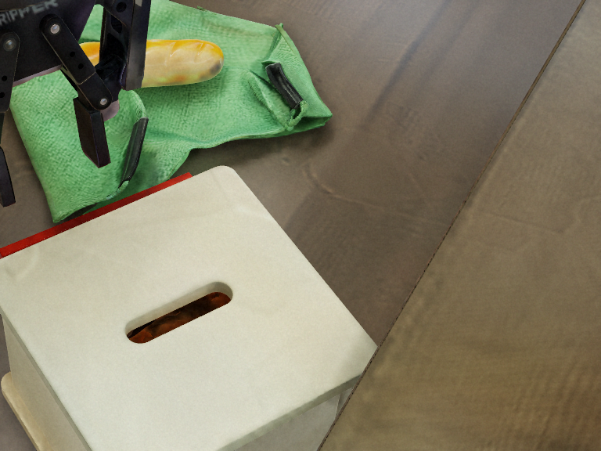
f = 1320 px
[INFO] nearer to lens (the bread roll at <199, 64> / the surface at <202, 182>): surface at <202, 182>
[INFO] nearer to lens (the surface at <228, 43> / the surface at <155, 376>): surface at <155, 376>
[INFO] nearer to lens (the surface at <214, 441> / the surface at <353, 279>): surface at <214, 441>
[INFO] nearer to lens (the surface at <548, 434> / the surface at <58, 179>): surface at <548, 434>
